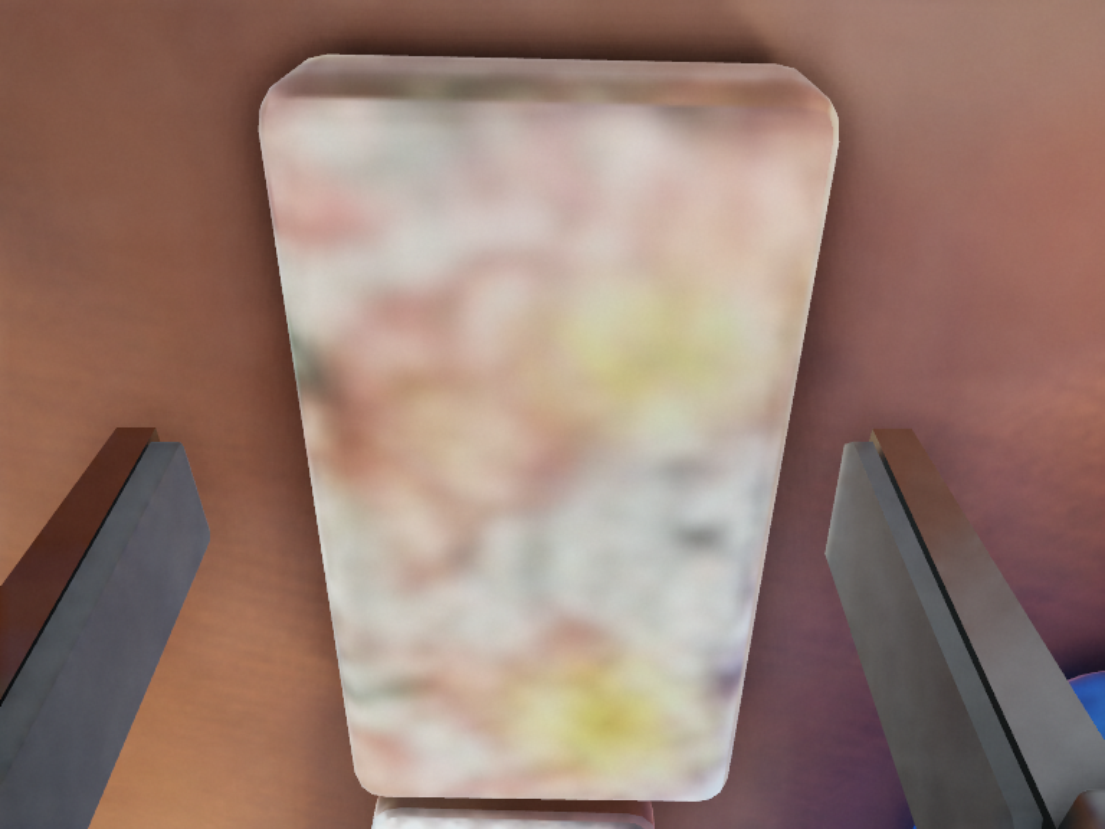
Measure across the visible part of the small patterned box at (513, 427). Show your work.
Real span ≈ 5.4 cm
Edge pixels: (302, 424), (786, 432)
Span in the image = sqrt((786 - 302)^2 + (432 - 424)^2) = 484 px
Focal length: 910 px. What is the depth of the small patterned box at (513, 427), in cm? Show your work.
Distance from the camera = focal length * real span / span in the image = 910 * 5.4 / 484 = 10.2 cm
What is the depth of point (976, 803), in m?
0.066
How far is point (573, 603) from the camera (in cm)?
11.5
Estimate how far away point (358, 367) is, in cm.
9.7
